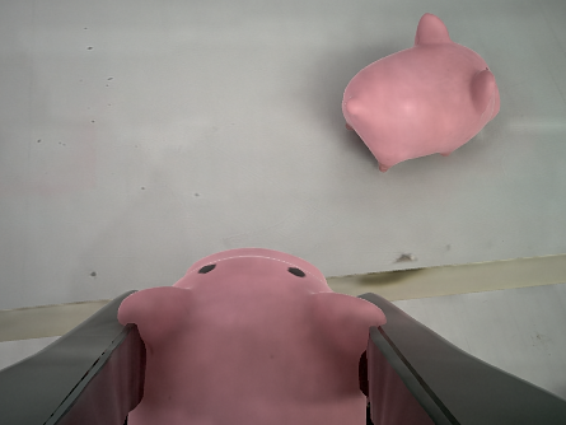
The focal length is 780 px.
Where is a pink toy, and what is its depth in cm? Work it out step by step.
Location: (441, 106)
Opposite edges: (367, 147), (475, 52)
Size in the image = √((475 - 367)² + (147 - 52)²) = 144 px
True size ≈ 4.0 cm
Distance from the camera = focal length × true size / size in the image = 780 × 4.0 / 144 = 21.7 cm
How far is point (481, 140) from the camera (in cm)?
22.6
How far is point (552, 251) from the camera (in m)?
0.204
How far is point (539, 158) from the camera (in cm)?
22.2
